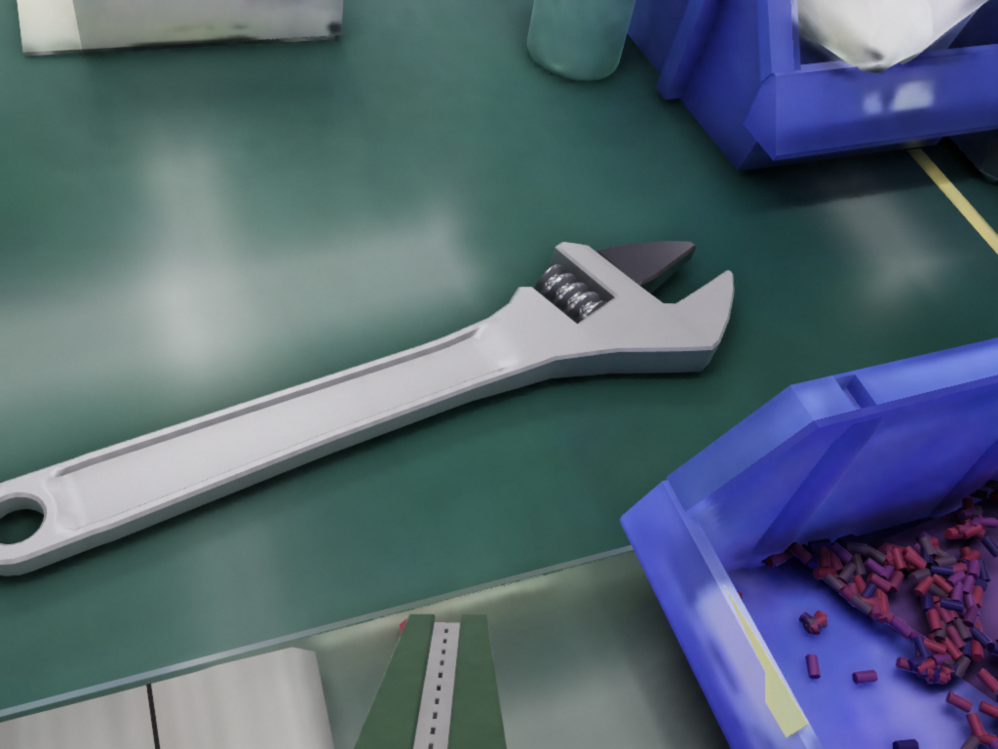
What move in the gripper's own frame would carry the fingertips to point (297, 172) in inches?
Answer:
left 3.2; up 4.2; forward 10.7
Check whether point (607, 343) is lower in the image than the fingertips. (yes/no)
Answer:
no
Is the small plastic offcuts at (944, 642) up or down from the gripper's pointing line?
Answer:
down
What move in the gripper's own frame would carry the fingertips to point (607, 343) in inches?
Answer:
right 2.0; up 1.5; forward 8.1
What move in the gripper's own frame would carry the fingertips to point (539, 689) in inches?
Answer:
right 0.9; down 2.4; forward 4.7
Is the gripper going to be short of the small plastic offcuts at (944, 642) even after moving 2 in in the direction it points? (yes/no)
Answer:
yes
